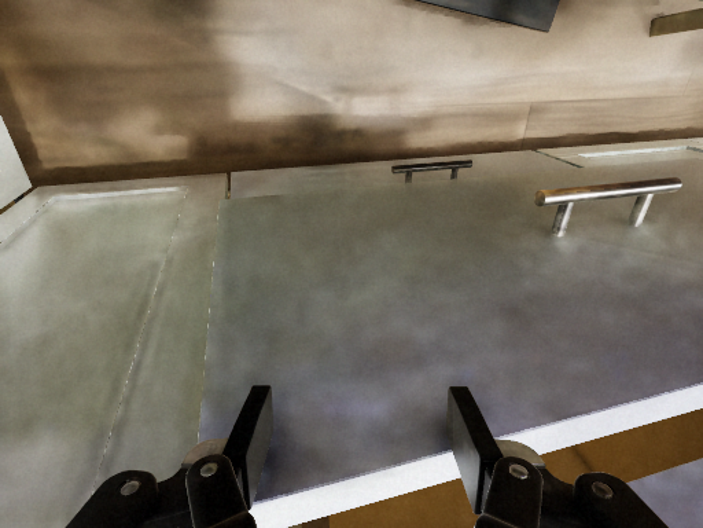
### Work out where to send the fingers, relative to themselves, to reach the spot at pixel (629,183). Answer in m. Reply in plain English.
Relative to the gripper's fingertips, the spot at pixel (629,183) is positioned 0.210 m to the right, 0.071 m up and 0.163 m forward.

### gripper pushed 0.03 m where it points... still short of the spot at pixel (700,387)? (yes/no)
No

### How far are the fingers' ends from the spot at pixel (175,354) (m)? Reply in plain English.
Distance from the fingertips to the spot at pixel (175,354): 0.178 m.

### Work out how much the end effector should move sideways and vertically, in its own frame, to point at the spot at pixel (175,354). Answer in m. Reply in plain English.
To line the gripper up with the spot at pixel (175,354) in its own frame, it should move 0.131 m to the left and 0.046 m down.

